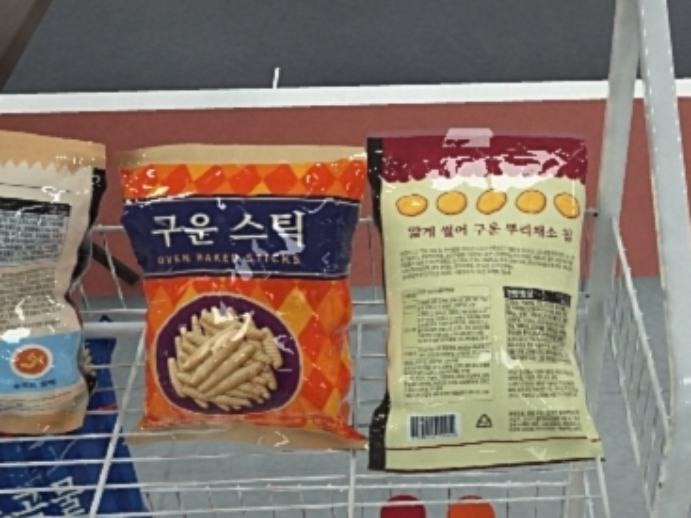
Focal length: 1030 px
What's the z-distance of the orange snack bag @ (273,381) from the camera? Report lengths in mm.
661 mm

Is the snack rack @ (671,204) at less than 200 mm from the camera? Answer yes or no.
No

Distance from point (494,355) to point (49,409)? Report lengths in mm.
309 mm

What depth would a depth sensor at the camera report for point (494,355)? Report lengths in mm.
650 mm

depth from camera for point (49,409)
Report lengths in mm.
731 mm

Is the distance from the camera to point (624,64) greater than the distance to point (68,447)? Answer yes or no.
No

